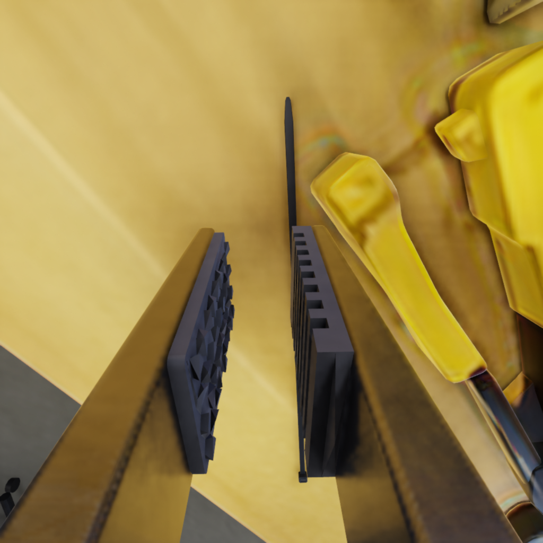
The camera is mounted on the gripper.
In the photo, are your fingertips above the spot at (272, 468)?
yes
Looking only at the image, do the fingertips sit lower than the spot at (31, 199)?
yes
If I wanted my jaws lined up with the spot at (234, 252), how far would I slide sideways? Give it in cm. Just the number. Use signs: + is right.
-1.2
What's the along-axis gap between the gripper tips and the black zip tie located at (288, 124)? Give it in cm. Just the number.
4.7
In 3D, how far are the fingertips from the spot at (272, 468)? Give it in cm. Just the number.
16.3
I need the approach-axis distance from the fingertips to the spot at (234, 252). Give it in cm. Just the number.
4.9
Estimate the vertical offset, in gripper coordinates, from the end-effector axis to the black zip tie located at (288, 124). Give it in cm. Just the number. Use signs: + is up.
2.8
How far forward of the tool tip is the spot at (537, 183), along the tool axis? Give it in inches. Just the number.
1.0
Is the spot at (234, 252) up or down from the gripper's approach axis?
down
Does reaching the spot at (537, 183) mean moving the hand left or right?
right
